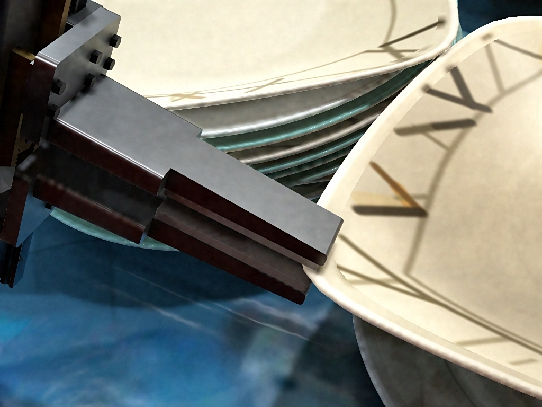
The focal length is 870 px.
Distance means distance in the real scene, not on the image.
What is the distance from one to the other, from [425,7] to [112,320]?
0.192 m

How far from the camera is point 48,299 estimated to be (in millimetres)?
387

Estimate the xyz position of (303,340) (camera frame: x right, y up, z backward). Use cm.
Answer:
(1.3, -5.6, -35.4)

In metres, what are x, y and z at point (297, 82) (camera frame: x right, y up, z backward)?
(0.011, 0.048, -0.344)

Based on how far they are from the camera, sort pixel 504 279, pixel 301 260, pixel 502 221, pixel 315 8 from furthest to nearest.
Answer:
1. pixel 315 8
2. pixel 502 221
3. pixel 504 279
4. pixel 301 260

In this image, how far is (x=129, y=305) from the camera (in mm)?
380

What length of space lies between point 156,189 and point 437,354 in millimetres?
86

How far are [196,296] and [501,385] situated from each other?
132mm

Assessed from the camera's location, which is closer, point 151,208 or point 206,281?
point 151,208

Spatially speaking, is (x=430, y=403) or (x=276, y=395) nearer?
(x=430, y=403)

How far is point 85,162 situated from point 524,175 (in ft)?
0.515

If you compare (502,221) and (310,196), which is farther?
(310,196)

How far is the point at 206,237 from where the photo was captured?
247 millimetres

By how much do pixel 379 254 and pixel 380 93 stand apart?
113 mm

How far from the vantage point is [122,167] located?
235 millimetres

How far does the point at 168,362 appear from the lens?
355 millimetres

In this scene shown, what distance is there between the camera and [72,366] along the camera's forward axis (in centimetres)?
35.8

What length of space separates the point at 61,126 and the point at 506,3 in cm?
37.7

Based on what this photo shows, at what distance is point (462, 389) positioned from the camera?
1.012ft

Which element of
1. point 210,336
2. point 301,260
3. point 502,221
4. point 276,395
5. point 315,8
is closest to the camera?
point 301,260

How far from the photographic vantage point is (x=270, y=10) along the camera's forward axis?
424 millimetres

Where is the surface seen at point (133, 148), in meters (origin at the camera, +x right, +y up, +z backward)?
(-0.038, 0.015, -0.237)

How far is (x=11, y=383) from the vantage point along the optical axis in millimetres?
354
